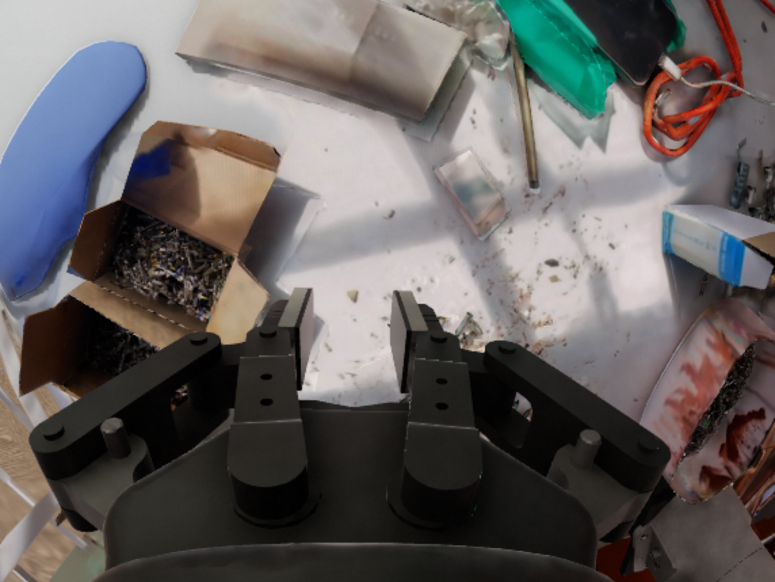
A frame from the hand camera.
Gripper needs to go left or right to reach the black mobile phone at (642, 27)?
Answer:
I'm going with right.
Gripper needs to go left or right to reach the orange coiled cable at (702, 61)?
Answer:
I'm going with right.
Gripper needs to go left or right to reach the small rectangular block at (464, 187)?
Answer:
I'm going with right.
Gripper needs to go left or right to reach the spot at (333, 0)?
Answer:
I'm going with left.
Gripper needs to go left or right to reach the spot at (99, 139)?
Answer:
I'm going with left.
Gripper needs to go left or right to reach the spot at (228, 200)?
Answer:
I'm going with left.
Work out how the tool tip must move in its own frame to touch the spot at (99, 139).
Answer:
Move the gripper 16.9 cm to the left, 7.8 cm up and 11.6 cm forward.
